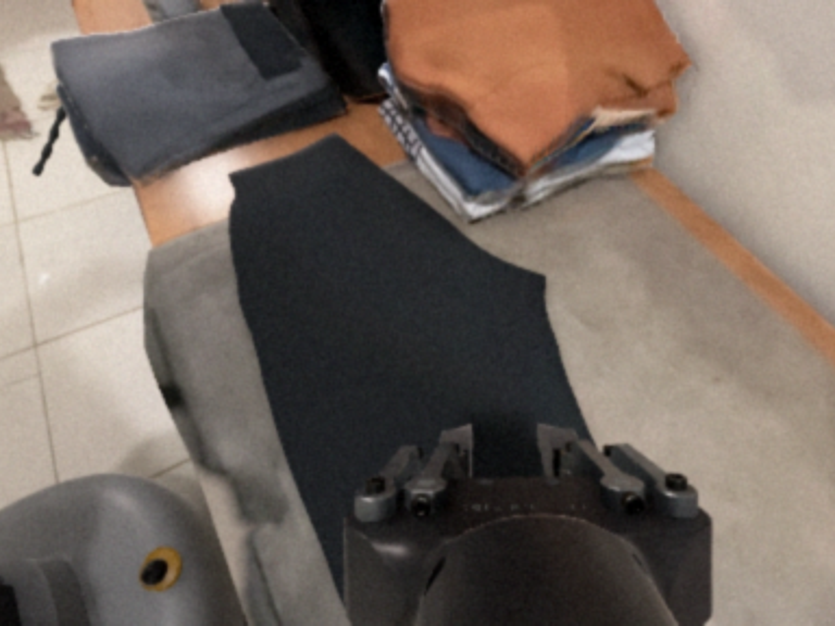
the folded grey trousers at (x=155, y=98) along-axis offset from fingertips (mm): 185
the folded grey trousers at (x=155, y=98) left/right from fingers (mm; use signs: + is left): +309
sideways offset of the folded blue garment at (x=453, y=153) from fingertips (mm; use signs: + is left): +35
the spot at (x=805, y=131) left/right from fingers (mm; positive means left): -232
delta to the spot at (x=562, y=170) (gripper frame) (mm; use signs: + is left and down and forward): -61, -183, +173
the folded blue garment at (x=453, y=153) approach-axis distance ahead of gripper (mm): 156
Wrist image vertical direction from the tool axis for the folded blue garment at (x=453, y=153): up
the folded grey trousers at (x=155, y=98) vertical offset from gripper line, gripper frame (mm; positive means down): -251
